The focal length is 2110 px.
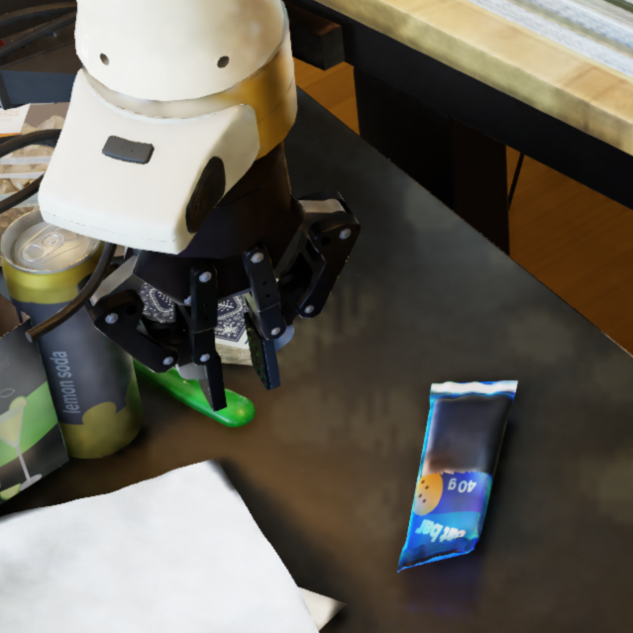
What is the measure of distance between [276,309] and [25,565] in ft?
0.75

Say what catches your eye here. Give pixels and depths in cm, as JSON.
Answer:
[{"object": "white napkin", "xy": [77, 574], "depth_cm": 112.0}, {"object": "blue snack packet", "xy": [474, 405], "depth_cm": 117.8}]

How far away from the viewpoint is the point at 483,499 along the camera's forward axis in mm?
1128

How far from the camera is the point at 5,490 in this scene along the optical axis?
3.819ft

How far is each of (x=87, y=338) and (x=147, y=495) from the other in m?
0.10

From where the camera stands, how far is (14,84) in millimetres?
944

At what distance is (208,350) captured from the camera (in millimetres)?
1003

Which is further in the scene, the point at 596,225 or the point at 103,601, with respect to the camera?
the point at 596,225

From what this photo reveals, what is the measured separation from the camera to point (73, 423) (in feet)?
3.83

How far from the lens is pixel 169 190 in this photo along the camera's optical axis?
33.38 inches

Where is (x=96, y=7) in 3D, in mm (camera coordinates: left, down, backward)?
(86, -121, -830)

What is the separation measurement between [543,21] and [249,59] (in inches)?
21.88

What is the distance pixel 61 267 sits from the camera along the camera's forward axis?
109.6 cm

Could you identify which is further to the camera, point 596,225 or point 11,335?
point 596,225

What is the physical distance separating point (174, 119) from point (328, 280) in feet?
0.56

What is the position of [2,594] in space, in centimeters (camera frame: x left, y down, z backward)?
(16.5, 14.6, -110.4)

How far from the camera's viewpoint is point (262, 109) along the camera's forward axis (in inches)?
34.41

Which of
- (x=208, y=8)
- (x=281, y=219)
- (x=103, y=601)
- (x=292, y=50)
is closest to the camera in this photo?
(x=208, y=8)
